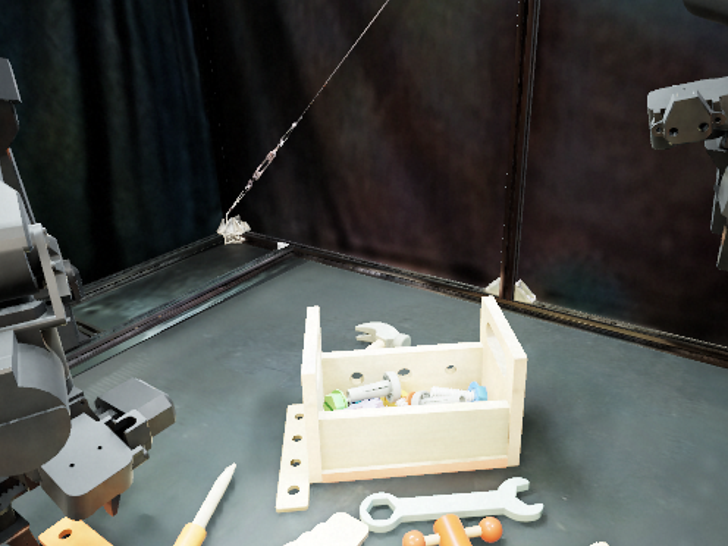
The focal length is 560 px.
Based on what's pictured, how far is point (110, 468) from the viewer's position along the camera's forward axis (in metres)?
0.396

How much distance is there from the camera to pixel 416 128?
84.5 cm

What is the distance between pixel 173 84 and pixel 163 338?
463mm

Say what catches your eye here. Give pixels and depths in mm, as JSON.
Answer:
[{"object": "screwdriver", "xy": [197, 533], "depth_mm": 483}, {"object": "wooden toolbox", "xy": [339, 452], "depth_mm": 540}, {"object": "grey wrench", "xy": [429, 504], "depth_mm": 505}]

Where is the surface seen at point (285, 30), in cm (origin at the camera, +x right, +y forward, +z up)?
(-12.7, 92.3, 39.5)

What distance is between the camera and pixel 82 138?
0.904m

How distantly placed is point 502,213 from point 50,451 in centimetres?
63.9

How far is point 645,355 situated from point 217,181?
821 mm

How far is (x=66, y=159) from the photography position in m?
0.898

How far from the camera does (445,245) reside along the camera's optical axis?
0.891 m

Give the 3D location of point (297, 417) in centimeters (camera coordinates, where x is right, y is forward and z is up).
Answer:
(-7.5, 64.1, -16.3)

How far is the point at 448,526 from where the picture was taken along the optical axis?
46.4cm

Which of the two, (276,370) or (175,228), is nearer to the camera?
(276,370)

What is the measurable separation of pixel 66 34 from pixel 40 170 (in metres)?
0.206

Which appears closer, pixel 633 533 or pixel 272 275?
pixel 633 533

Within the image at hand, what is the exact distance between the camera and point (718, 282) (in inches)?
26.48

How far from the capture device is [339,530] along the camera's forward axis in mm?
490
